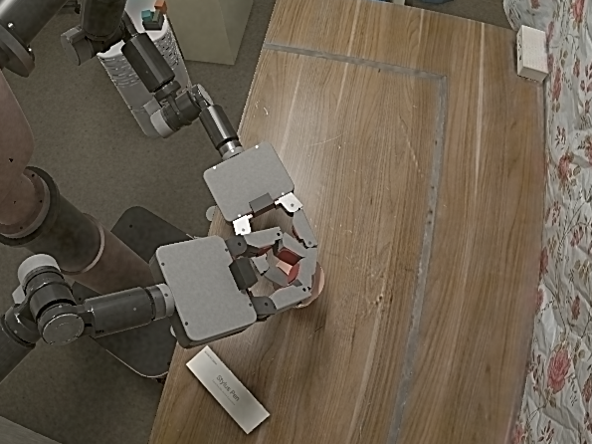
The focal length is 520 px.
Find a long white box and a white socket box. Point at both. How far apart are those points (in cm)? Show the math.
Long white box: pixel (232, 393), depth ≈ 100.4 cm
White socket box: pixel (533, 46), depth ≈ 111.3 cm
Offset in the image plane ≈ 110.2 cm
Depth offset = 111.3 - 100.4 = 10.9 cm
Total distance = √(offset in the image plane² + depth offset²) = √(110.2² + 10.9²) = 110.7 cm
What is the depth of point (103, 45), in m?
0.983
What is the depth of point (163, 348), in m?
1.696
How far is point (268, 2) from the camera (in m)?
2.400
